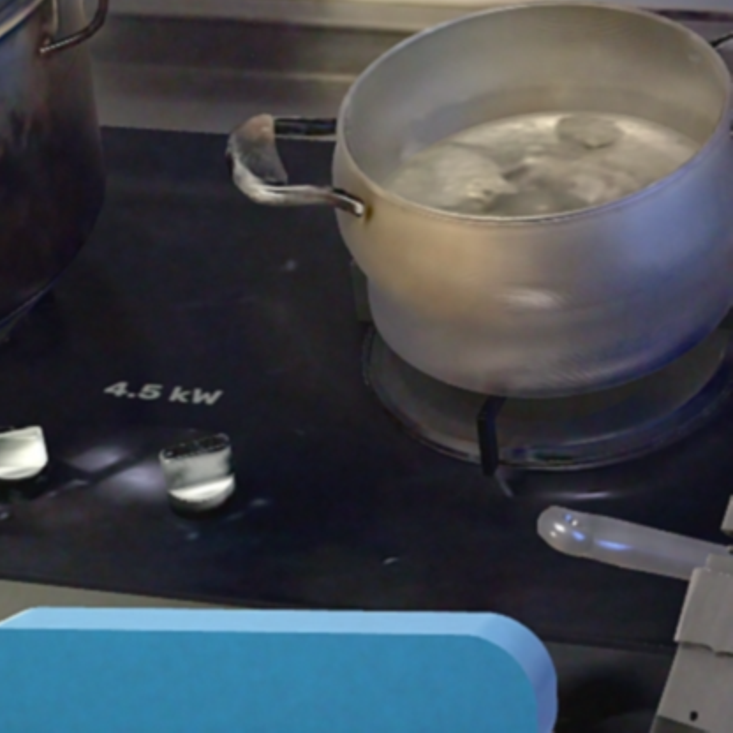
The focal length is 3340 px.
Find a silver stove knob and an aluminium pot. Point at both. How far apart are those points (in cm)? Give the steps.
Silver stove knob: pixel (207, 488), depth ≈ 174.9 cm
Aluminium pot: pixel (562, 266), depth ≈ 166.6 cm
Gap across the image ≈ 21.3 cm
Depth gap = 174.9 - 166.6 = 8.3 cm
Distance = sqrt(gap across the image^2 + depth gap^2) = sqrt(21.3^2 + 8.3^2) = 22.9 cm
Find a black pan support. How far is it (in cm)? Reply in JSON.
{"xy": [496, 404], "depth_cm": 173.8}
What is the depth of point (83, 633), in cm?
84.4
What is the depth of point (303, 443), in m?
1.793
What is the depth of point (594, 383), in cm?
172.2
